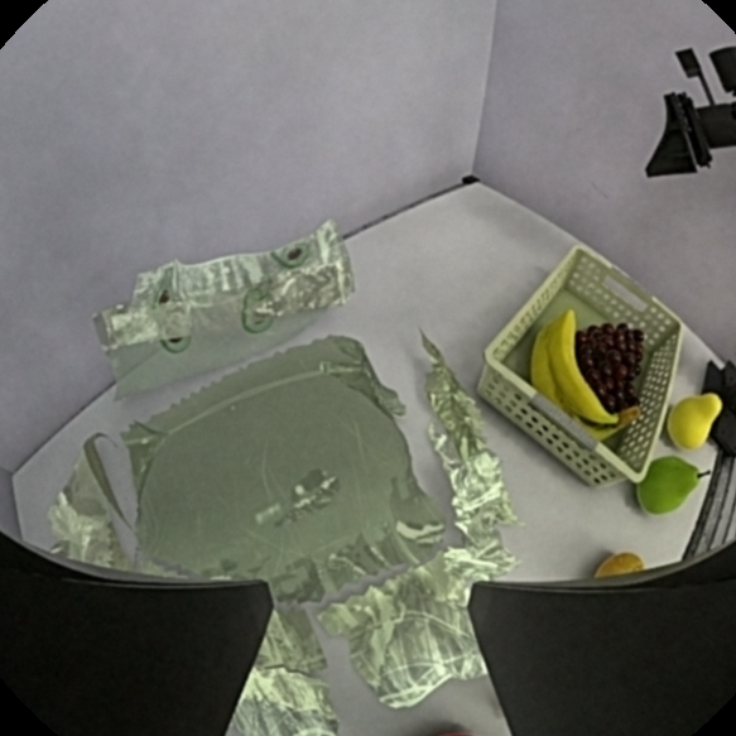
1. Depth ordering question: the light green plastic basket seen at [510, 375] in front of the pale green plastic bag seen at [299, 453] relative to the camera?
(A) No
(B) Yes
B
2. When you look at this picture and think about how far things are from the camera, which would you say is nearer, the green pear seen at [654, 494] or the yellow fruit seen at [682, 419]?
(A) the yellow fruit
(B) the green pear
B
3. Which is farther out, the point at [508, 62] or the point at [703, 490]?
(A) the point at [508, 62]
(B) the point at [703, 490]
A
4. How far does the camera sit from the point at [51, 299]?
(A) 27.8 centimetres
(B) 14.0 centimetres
A
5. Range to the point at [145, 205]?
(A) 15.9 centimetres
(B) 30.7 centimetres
B
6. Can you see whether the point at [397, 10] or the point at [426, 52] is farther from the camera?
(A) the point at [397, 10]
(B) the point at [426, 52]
B
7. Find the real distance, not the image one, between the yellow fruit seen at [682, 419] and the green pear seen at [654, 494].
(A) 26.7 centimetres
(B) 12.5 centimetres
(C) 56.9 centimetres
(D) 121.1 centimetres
B
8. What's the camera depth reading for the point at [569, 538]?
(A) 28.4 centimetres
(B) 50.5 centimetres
A
